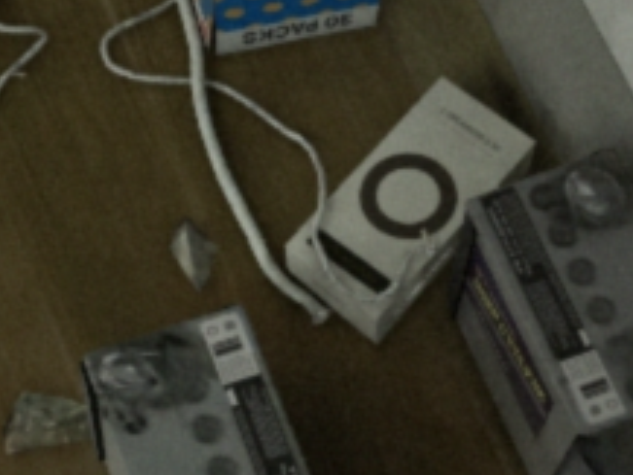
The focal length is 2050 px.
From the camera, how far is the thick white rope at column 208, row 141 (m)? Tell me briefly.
It's roughly 1.97 m from the lens.
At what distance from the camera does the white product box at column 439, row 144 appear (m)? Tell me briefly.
1.93 m.
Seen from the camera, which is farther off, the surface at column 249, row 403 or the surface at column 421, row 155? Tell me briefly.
The surface at column 421, row 155, I'd say.
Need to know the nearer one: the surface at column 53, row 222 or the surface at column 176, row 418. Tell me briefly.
The closer one is the surface at column 176, row 418.
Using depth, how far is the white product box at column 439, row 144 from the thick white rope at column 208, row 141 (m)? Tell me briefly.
About 0.22 m apart.
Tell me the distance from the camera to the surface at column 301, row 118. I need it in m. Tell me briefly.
2.00 m from the camera.
